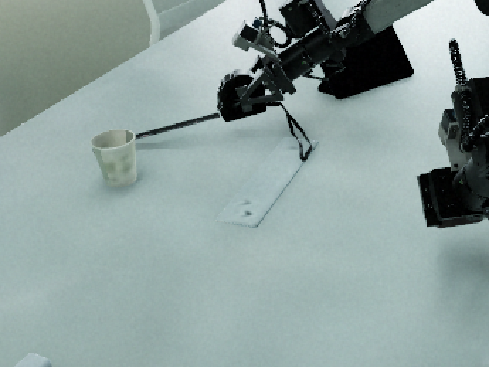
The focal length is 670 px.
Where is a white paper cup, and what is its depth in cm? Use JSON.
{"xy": [114, 170], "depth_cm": 112.2}
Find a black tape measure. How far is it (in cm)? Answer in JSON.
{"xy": [238, 80], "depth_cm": 122.4}
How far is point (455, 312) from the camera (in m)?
0.847
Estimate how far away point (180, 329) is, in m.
0.836
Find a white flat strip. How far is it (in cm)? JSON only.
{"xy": [285, 156], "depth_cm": 121.5}
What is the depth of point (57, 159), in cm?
123.7
